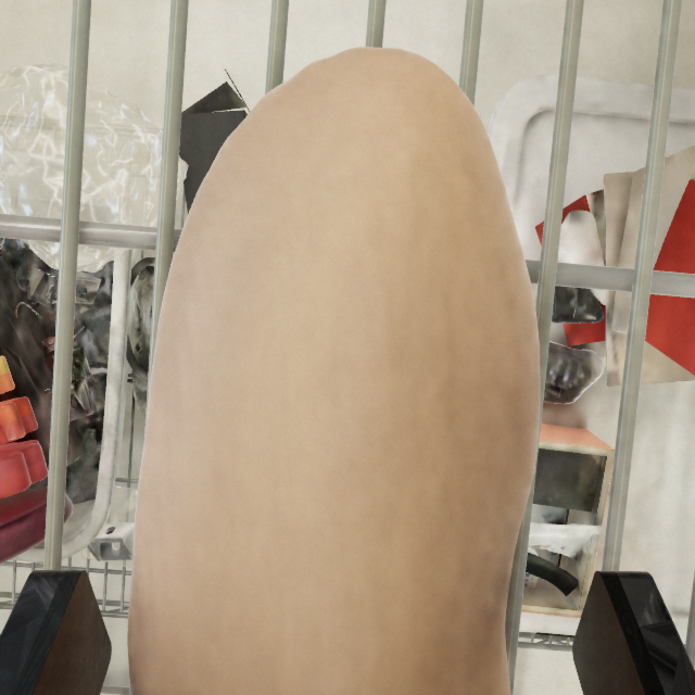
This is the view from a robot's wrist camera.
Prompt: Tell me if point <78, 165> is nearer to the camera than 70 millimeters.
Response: No

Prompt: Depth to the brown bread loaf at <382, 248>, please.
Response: Around 86 millimeters

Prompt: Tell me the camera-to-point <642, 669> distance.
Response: Around 85 millimeters

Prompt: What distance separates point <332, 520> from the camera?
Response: Around 87 millimeters

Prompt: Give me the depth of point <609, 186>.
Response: Around 450 millimeters

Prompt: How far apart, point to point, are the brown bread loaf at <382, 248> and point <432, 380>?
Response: Around 19 millimeters

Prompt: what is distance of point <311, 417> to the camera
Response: Around 87 millimeters

